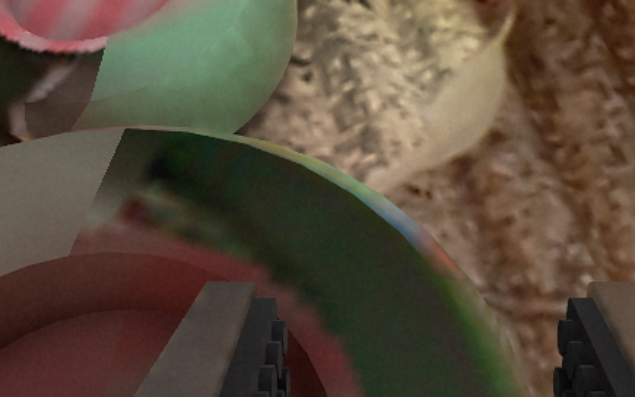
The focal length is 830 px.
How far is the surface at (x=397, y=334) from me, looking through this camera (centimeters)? 8.3cm
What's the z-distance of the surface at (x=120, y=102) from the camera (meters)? 0.179m
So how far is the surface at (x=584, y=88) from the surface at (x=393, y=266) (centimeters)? 13.3cm
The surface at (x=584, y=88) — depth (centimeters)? 20.2cm
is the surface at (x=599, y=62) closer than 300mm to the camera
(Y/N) Y
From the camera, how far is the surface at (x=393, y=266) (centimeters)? 8.7cm
